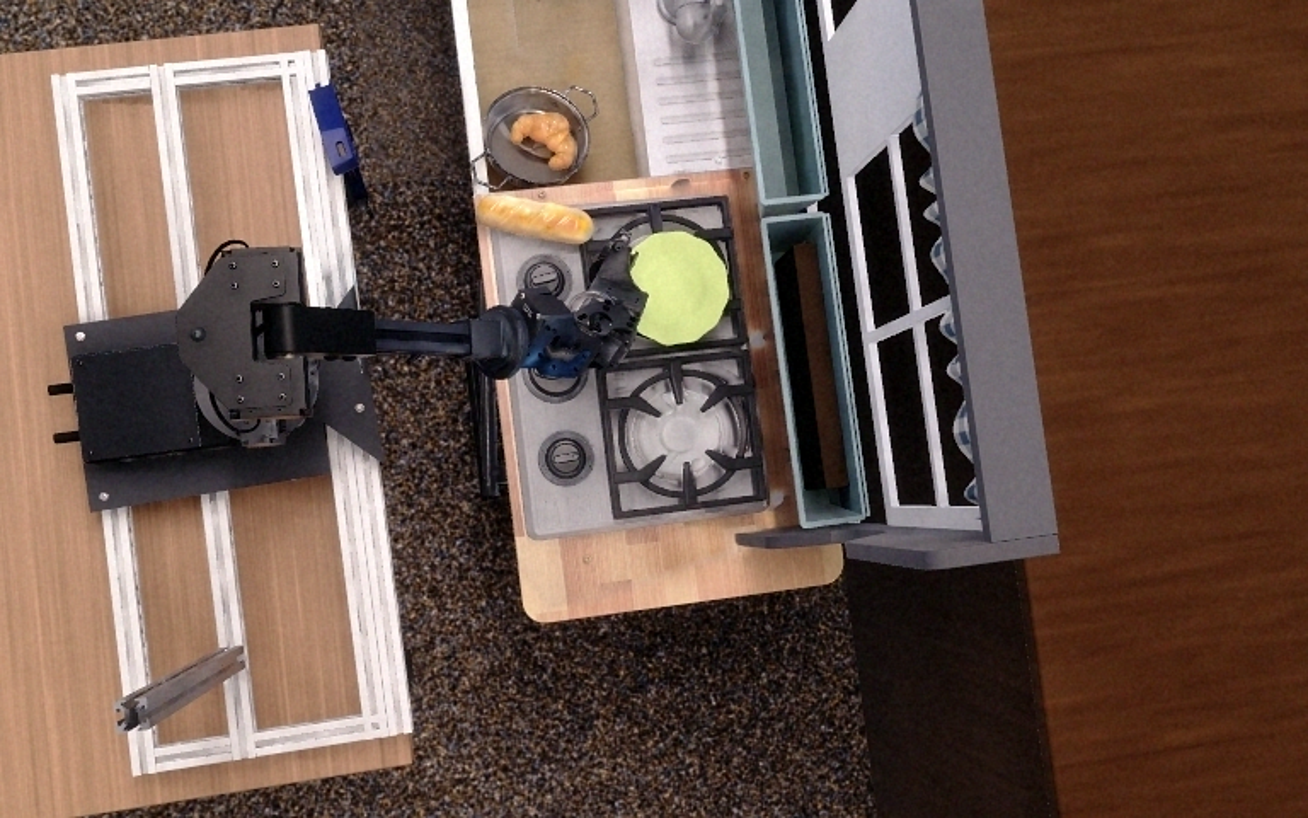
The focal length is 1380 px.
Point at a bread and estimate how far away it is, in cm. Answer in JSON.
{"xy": [556, 220], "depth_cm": 120.2}
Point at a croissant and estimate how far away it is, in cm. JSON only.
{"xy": [559, 142], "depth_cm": 127.7}
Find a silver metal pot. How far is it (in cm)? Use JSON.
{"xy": [510, 157], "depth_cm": 128.2}
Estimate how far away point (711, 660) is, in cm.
176.2
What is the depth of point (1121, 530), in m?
1.128
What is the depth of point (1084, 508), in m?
1.126
